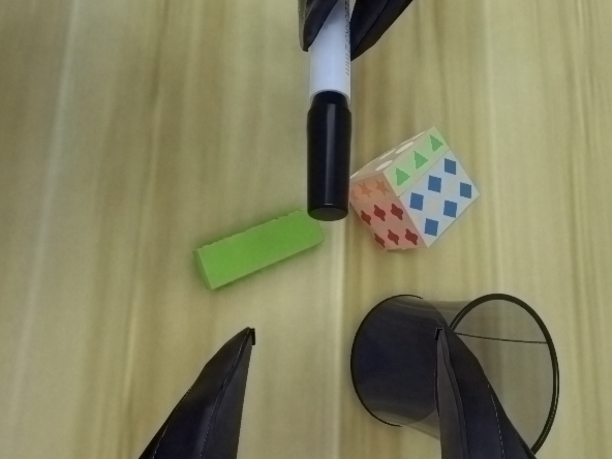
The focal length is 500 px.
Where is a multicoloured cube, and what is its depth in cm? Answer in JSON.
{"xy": [418, 177], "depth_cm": 30.1}
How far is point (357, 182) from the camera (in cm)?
31.5
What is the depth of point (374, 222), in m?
0.326
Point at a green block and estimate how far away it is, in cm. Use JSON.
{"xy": [224, 270], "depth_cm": 27.2}
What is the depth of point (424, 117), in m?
0.386
